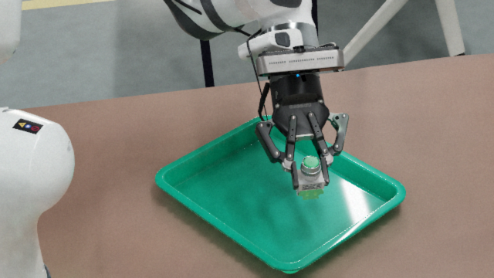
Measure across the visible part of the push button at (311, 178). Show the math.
Actual size: about 3.7 cm
Opposite edges: (297, 177), (324, 179)
Size in pixels = sqrt((324 - 297)^2 + (179 - 177)^2) = 27 px
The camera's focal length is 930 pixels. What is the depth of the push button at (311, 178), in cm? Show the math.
Distance from the camera = focal length * actual size / size in pixels = 930 * 3.7 / 27 = 127.4 cm
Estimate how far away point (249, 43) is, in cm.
132.3
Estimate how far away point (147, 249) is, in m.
1.391
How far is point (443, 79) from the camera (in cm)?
172.6
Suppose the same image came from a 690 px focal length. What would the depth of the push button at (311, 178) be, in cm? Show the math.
Distance from the camera = focal length * actual size / size in pixels = 690 * 3.7 / 27 = 94.6 cm
